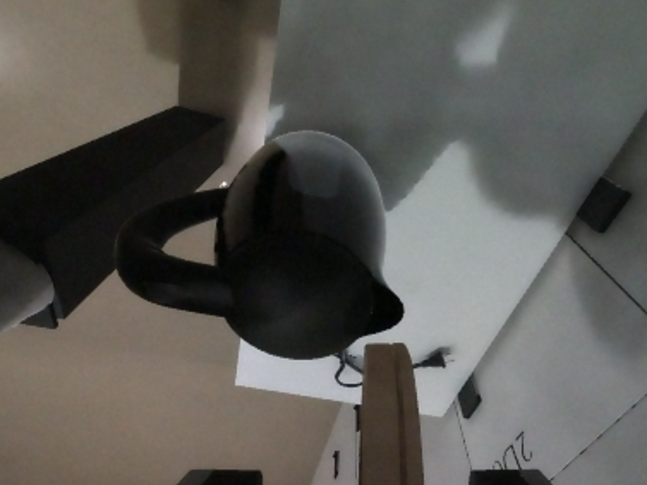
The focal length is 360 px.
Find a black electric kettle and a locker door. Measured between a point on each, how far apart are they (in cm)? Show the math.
Black electric kettle: pixel (313, 233), depth ~ 23.2 cm
Locker door: pixel (531, 410), depth ~ 48.2 cm
Offset across the image ~ 32.3 cm
Depth offset = 48.2 - 23.2 = 25.0 cm
Distance = sqrt(offset across the image**2 + depth offset**2) = sqrt(32.3**2 + 25.0**2) = 40.8 cm
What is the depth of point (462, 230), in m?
0.474
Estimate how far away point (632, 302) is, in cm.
37.0
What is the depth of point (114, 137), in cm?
76.8
